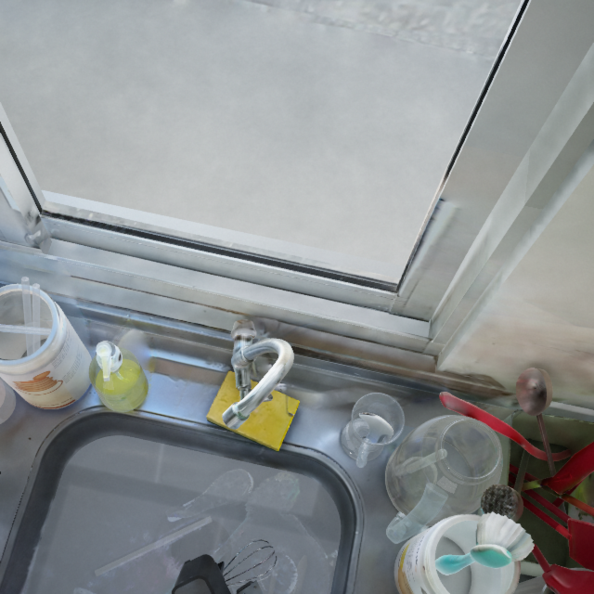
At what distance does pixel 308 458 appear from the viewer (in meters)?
1.054

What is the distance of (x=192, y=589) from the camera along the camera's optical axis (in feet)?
2.976

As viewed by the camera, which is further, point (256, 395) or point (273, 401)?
point (273, 401)

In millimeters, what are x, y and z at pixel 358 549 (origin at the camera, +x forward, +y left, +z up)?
(1011, -78, -320)

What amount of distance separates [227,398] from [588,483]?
46.6 cm

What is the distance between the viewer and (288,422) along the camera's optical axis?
1.044m

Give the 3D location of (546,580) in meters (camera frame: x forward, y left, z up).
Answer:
(0.844, -0.263, -0.299)

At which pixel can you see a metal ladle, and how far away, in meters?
[536, 399], 0.959 meters

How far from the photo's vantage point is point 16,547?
99.2 cm

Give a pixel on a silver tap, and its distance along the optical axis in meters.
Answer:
(248, 354), 0.976 meters

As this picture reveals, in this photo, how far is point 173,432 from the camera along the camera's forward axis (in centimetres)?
107.1

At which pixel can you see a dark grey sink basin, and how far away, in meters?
(235, 445), 1.066 meters

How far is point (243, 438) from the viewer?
1.056 meters

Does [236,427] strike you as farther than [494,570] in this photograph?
No

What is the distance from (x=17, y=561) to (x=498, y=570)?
588 mm

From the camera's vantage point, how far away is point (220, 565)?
3.424ft

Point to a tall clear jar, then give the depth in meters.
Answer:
(443, 497), 0.870 meters

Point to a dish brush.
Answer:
(495,543)

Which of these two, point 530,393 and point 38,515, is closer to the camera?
point 530,393

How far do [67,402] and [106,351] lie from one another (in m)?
0.157

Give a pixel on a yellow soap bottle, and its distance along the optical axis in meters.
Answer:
[125,374], 0.973 meters

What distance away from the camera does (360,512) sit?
3.376 ft

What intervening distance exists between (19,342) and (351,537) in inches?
19.67
